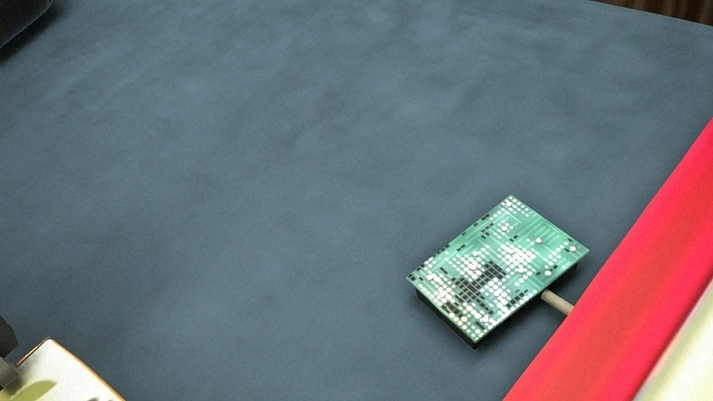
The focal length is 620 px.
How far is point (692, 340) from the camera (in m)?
0.185
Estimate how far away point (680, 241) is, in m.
0.207
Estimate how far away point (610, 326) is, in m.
0.193
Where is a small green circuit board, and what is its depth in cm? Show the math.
Location: (515, 264)
Edge pixels: (448, 326), (566, 233)
Apparent size = sqrt((566 - 448)^2 + (326 - 233)^2) = 150 px
Actual size ≈ 5.3 cm
Depth = focal length * actual size / apparent size = 620 * 5.3 / 150 = 21.9 cm
